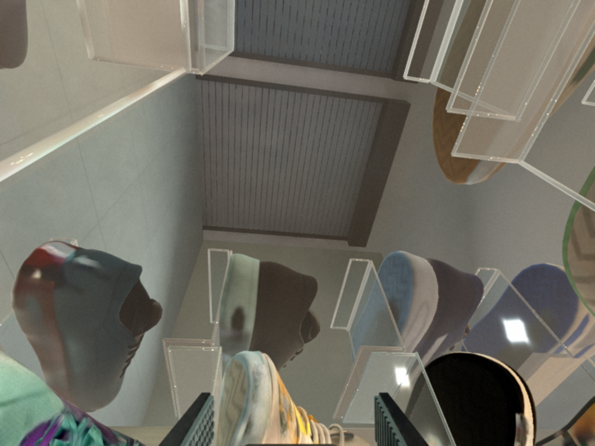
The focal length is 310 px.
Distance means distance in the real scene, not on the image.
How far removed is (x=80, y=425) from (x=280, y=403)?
14.8cm

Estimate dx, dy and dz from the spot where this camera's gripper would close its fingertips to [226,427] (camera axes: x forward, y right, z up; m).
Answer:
(0.007, -0.040, -0.018)

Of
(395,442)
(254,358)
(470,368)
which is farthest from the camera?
(470,368)

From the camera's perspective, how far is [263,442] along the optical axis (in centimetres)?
16.5

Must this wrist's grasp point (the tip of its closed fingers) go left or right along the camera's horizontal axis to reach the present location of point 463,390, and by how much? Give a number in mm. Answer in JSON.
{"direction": "right", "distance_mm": 114}

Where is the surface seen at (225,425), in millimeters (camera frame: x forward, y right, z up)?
(186, -43, -121)

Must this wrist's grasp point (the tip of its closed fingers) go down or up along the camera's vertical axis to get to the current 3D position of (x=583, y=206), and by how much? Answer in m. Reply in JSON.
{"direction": "up", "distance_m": 0.109}

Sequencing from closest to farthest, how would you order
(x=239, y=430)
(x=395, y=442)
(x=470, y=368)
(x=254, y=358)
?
(x=395, y=442) → (x=239, y=430) → (x=254, y=358) → (x=470, y=368)

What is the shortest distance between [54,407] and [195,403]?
116 mm

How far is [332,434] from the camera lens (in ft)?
0.858

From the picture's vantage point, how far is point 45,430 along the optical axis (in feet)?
0.616

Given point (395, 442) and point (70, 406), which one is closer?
point (395, 442)

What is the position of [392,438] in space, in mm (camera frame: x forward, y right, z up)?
(131, 40, -91)

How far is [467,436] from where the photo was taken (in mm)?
203

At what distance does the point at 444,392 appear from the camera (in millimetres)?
227

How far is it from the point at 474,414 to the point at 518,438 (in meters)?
0.027

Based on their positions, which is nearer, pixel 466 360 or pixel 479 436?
pixel 479 436

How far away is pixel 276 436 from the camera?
0.170m

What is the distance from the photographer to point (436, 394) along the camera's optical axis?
9.24 inches

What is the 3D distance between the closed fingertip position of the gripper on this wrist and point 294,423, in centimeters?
4.1

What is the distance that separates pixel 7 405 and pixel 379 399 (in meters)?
0.198

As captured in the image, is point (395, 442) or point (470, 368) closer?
point (395, 442)

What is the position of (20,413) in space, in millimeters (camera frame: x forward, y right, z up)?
(174, -155, -106)

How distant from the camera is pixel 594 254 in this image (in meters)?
0.131

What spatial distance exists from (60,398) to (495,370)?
0.958 feet

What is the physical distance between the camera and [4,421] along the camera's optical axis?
0.543ft

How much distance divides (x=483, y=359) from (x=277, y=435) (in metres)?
0.140
